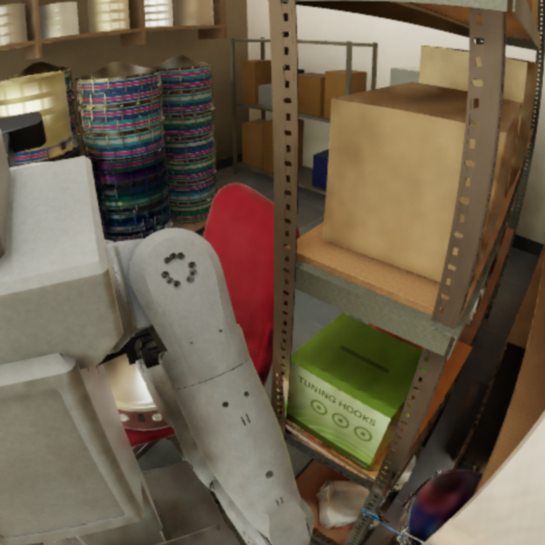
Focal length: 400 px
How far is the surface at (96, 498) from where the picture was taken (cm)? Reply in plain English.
I'd say 33.3 cm.

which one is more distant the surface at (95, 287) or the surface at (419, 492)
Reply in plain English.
The surface at (419, 492) is further.

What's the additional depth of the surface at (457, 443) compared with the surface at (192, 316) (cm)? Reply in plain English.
92.1 cm, approximately.

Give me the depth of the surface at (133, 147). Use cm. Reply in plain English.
It's roughly 195.9 cm from the lens.

